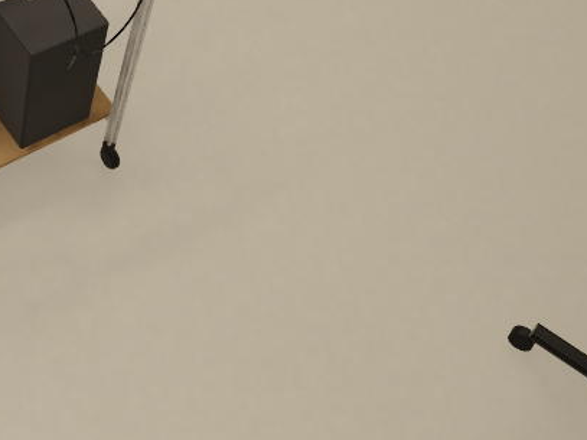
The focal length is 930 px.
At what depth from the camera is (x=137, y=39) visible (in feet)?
5.41

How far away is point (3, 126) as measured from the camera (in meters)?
1.78

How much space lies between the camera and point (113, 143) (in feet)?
6.41

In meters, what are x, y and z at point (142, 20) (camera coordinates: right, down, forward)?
(-0.264, -0.347, 1.605)

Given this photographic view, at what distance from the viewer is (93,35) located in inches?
62.84

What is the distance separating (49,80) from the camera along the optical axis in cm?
162.3

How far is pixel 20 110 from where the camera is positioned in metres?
1.67

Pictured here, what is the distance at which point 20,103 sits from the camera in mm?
1654

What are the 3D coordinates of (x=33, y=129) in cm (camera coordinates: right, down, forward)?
(-48.9, -17.1, 173.2)

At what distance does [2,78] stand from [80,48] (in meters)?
0.18

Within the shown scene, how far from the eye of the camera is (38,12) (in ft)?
5.14

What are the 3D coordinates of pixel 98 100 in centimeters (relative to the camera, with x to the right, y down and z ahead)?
(-39.7, -24.4, 187.9)

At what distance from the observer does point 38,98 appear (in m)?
1.65
